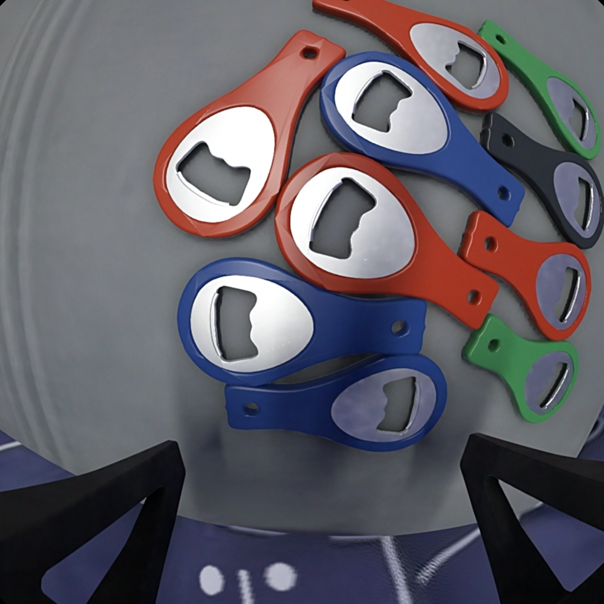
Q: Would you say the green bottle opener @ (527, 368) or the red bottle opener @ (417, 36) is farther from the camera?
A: The green bottle opener
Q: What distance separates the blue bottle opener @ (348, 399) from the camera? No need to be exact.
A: 11 cm
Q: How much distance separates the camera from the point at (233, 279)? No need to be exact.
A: 10 cm
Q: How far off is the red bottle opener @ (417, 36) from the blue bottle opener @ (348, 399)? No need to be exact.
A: 16 cm
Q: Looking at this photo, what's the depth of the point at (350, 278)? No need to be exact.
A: 10 cm
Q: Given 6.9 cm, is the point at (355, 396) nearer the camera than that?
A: No
